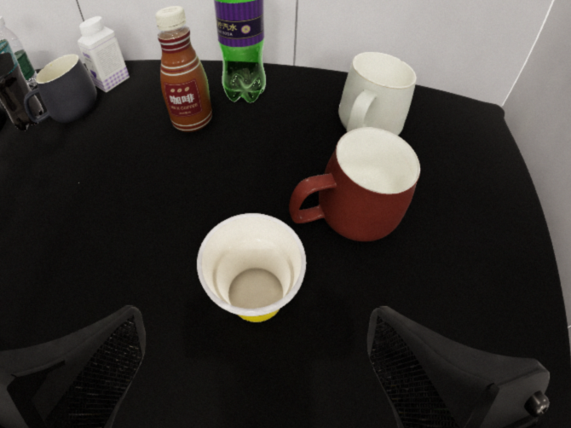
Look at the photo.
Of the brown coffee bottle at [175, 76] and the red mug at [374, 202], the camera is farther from the brown coffee bottle.
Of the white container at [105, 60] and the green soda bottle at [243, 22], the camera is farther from the white container.
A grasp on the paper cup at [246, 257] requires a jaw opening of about seven centimetres.
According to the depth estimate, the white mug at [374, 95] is thirty-three centimetres from the camera.
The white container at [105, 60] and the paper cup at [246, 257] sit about forty-one centimetres from each other.
